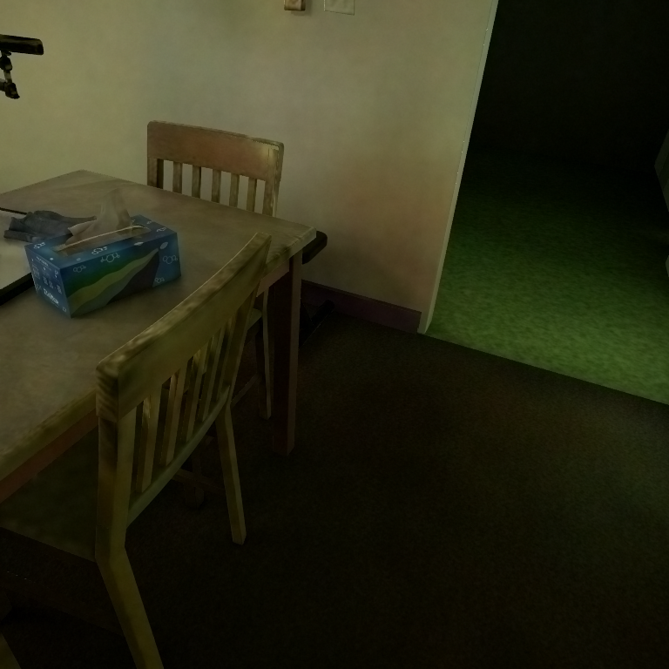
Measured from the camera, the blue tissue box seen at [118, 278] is 93 cm away.
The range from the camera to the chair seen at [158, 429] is 111 cm.
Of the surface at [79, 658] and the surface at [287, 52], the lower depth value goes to the surface at [79, 658].
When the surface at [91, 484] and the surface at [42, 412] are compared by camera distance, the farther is the surface at [91, 484].
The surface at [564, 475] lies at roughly 169 cm from the camera.
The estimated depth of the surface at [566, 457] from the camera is 176 cm.
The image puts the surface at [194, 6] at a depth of 202 cm.
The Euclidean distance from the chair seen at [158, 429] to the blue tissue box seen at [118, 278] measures 35 cm.
